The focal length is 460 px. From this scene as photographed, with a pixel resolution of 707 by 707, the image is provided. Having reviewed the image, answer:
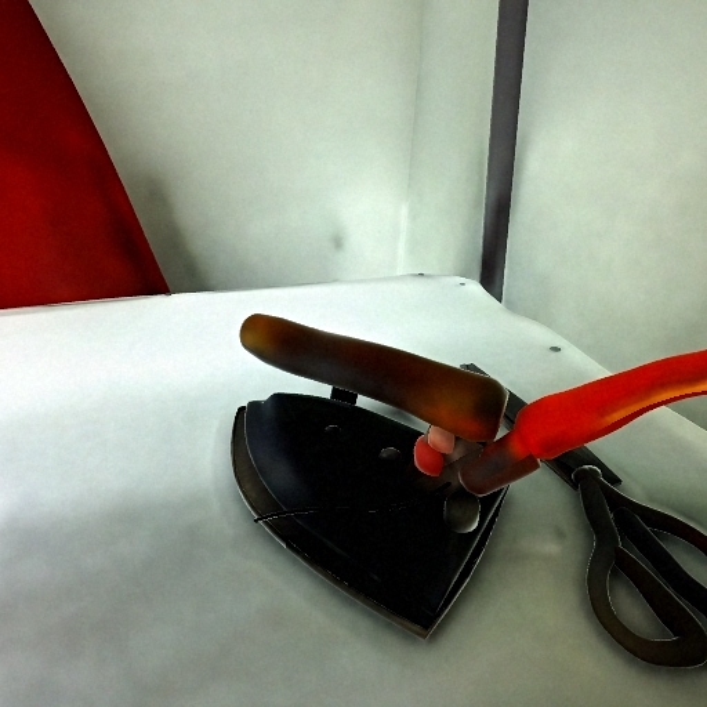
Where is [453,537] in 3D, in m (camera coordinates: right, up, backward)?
(0.055, -0.101, -0.251)

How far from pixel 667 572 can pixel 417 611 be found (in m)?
0.142

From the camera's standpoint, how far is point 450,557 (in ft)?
0.809

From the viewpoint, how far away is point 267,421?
336 mm

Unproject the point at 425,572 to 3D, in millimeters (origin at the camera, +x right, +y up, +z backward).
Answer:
(38, -113, -238)

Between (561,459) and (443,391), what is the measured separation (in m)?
0.156

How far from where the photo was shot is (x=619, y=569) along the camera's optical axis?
10.27 inches

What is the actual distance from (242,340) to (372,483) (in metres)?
0.128

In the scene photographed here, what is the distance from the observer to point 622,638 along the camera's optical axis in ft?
0.730

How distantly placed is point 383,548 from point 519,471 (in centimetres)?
8.5

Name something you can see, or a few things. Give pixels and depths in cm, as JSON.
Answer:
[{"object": "black steam iron", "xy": [369, 499], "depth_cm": 26.2}]

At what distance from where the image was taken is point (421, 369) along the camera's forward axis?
24.7 centimetres

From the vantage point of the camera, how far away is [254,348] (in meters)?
0.304

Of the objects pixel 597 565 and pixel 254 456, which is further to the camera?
pixel 254 456

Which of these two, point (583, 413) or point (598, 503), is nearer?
point (583, 413)

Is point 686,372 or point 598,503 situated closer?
point 686,372

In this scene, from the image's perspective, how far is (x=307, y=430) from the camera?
12.18 inches

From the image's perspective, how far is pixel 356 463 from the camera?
0.929 feet
